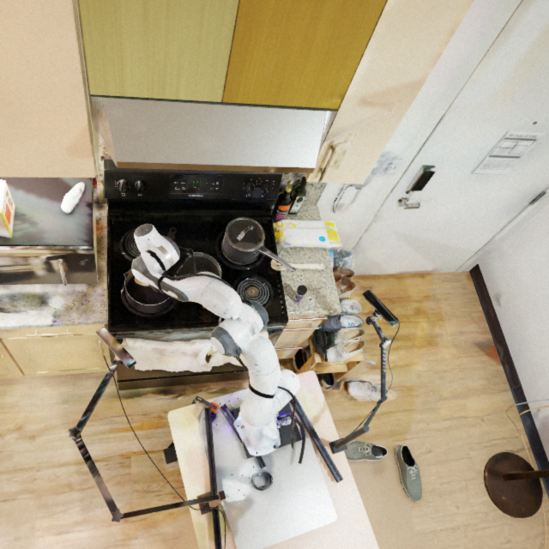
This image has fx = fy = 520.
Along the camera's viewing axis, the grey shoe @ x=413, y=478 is 2.94 meters out.
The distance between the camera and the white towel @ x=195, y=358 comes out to 2.27 meters.
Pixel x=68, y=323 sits 2.13 meters from the camera.
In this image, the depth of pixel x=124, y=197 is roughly 2.22 meters.
